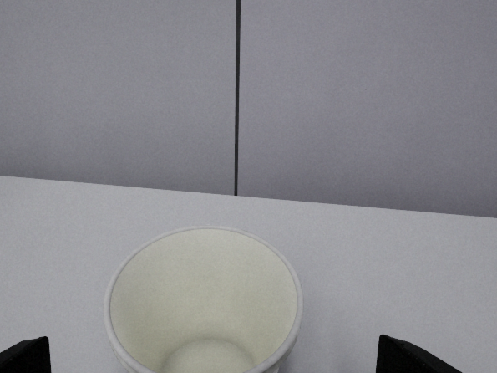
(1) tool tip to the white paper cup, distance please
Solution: 9.2 cm
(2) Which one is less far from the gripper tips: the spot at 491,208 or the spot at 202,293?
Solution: the spot at 202,293
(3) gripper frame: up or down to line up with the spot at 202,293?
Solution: down
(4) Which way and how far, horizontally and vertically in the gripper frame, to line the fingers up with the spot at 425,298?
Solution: right 13.6 cm, down 3.8 cm
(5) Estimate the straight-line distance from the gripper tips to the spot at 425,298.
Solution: 18.8 cm
